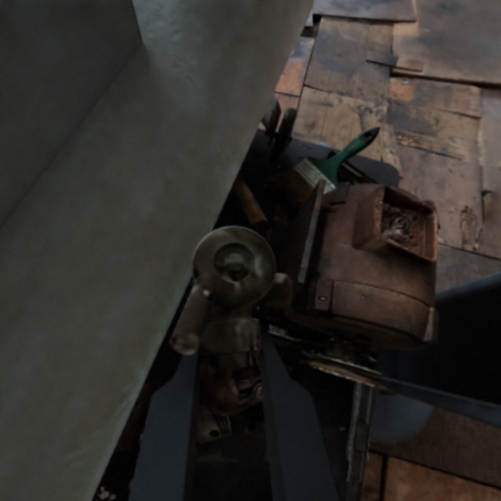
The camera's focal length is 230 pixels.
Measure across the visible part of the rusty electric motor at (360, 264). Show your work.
Physical size ≈ 24.3 cm
Edges: (350, 379), (367, 184)
Size in pixels = √((367 - 350)² + (379 - 184)²) = 196 px
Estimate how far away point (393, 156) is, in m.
1.384
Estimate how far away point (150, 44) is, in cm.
14.1
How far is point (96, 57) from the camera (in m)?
0.113
